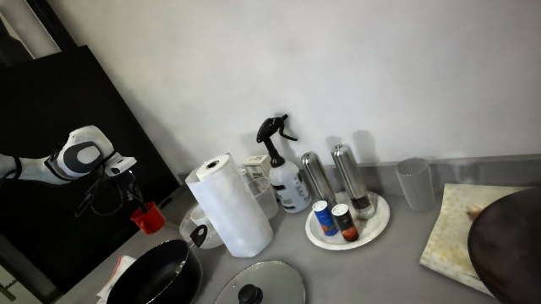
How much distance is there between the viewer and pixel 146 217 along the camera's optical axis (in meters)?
0.91

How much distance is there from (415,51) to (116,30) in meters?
1.08

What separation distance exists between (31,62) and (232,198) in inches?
42.37

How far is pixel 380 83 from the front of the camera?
621mm

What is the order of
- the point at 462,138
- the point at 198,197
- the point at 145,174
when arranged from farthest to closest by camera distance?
the point at 145,174, the point at 198,197, the point at 462,138

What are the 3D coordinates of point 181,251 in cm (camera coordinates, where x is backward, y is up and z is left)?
(-86.7, -31.9, 28.7)

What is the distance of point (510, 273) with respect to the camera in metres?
0.46

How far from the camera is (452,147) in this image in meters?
0.61

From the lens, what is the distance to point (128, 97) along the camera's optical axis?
1314mm

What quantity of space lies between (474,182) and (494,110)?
0.570 ft

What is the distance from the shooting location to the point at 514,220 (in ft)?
1.69

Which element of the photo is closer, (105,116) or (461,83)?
(461,83)

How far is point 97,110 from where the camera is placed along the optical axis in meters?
1.26

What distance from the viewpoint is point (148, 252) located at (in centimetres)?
85.6

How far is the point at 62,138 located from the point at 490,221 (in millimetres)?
1477

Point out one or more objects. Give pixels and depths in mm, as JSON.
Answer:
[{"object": "dark pepper shaker", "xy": [345, 219], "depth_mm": 640}, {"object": "white paper towel roll", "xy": [244, 223], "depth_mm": 748}, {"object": "spray bottle", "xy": [290, 192], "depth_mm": 839}, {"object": "black pot", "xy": [158, 280], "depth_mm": 863}, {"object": "red mug", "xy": [151, 219], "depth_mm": 917}]

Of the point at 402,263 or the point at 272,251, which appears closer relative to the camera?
the point at 402,263

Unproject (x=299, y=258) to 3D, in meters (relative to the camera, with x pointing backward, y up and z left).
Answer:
(-0.698, -0.277, -0.075)
